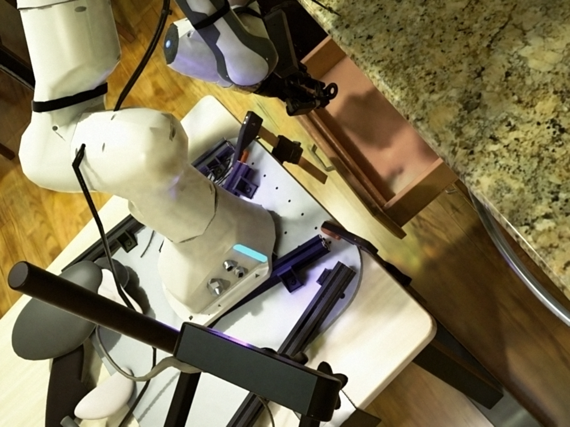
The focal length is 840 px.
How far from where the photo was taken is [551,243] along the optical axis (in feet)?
3.646

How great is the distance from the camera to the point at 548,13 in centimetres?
125.1

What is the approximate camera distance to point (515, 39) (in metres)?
1.262

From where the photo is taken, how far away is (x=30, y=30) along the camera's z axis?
102.2 cm

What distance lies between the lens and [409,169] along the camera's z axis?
5.397 ft

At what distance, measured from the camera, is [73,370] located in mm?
1426

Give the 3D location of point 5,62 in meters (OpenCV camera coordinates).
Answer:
(-0.426, -0.231, 1.278)

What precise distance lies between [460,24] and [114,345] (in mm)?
788

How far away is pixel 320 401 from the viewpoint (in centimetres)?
65.7

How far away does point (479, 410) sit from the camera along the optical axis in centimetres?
190.9

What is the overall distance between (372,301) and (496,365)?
89.0 cm

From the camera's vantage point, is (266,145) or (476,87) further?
(266,145)

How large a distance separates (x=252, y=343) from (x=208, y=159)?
0.351 metres

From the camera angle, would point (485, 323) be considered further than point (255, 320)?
Yes

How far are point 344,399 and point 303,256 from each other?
0.749ft

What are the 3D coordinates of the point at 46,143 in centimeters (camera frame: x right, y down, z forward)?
(-30.7, -9.0, 108.0)

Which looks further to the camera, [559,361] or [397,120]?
[559,361]
